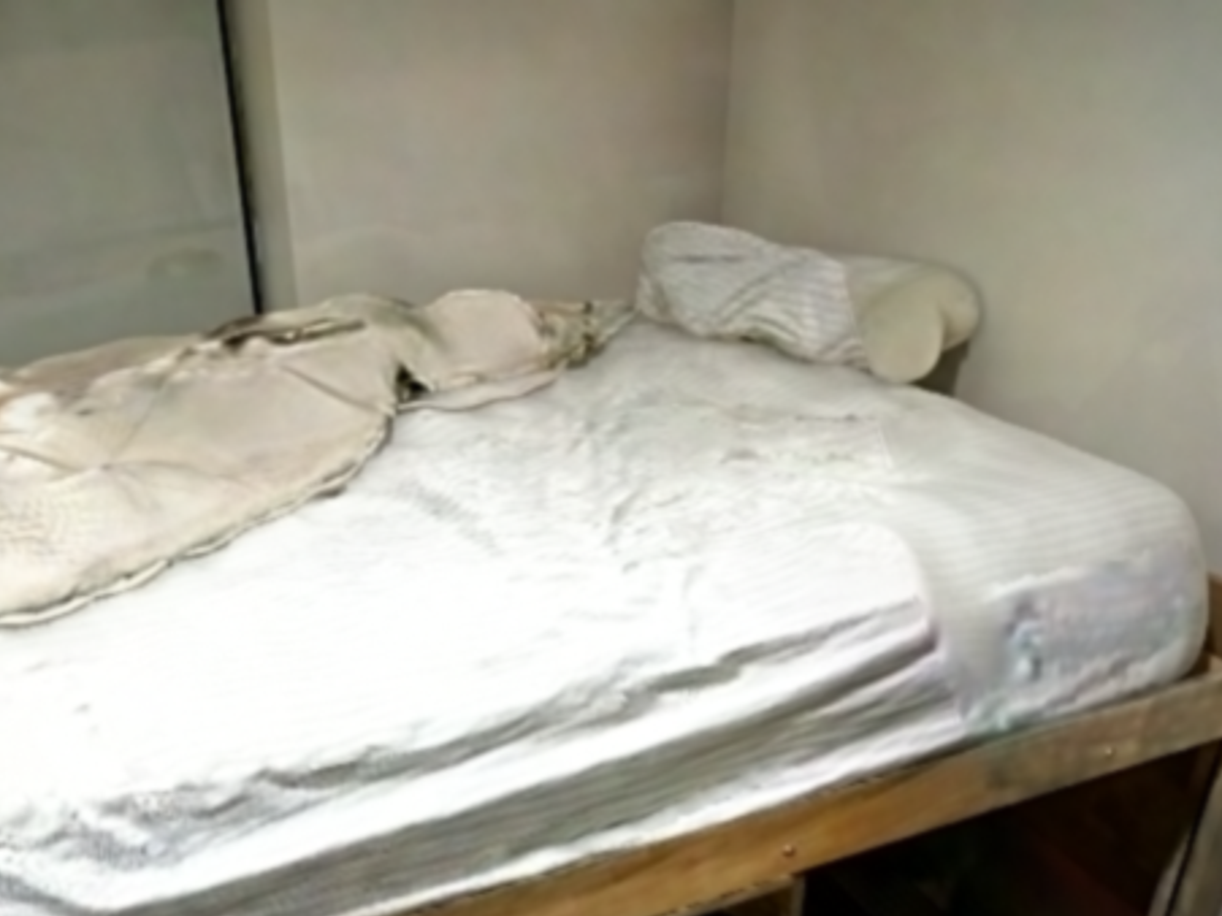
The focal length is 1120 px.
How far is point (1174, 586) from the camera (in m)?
1.49
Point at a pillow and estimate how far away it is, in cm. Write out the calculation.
Position in the image: (730, 269)
Edges: (639, 274), (972, 335)
Size in pixels = sqrt((972 - 639)**2 + (335 - 274)**2) = 339 px
Real size ~ 67.8 cm
Depth = focal length * real size / size in pixels = 1120 * 67.8 / 339 = 224.0 cm
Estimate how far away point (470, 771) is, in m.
1.13
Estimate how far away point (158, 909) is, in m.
1.02
